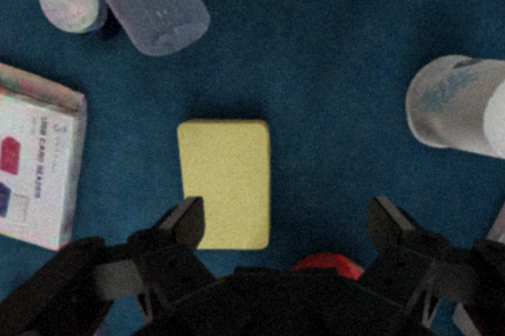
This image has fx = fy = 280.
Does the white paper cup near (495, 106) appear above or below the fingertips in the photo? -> above
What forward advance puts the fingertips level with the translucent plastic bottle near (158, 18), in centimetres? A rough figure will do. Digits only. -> 4
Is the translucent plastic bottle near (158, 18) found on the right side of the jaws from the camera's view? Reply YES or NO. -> NO
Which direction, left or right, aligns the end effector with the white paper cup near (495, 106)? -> right
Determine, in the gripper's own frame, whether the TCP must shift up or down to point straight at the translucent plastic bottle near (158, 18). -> up
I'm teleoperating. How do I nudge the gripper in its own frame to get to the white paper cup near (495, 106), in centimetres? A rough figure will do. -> 12 to the right, 5 up, 2 forward
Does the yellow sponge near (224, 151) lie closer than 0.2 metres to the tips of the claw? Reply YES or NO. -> YES
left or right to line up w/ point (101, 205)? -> left
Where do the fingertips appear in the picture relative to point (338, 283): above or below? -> above
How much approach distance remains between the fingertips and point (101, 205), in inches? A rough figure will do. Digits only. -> 4
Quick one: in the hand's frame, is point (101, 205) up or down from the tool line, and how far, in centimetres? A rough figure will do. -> 4 down
